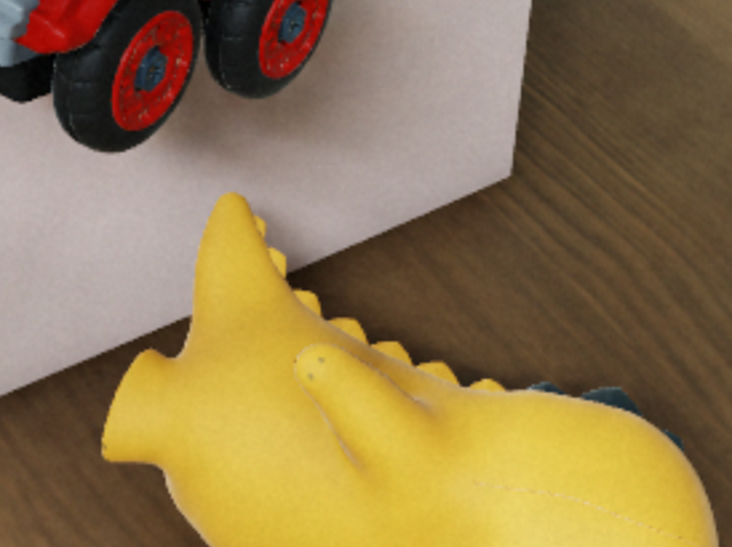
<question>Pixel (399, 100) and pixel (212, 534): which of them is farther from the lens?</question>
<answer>Pixel (399, 100).</answer>
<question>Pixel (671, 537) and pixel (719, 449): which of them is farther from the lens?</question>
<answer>Pixel (719, 449).</answer>
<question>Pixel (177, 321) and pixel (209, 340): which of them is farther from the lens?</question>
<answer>Pixel (177, 321).</answer>
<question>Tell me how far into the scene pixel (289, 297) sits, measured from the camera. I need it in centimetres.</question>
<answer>46.3 centimeters.</answer>
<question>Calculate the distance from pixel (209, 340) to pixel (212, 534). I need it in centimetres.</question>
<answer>4.4 centimeters.</answer>
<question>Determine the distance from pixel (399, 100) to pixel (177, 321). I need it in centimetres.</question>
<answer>8.6 centimeters.</answer>
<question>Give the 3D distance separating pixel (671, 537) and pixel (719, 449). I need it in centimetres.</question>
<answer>9.4 centimeters.</answer>
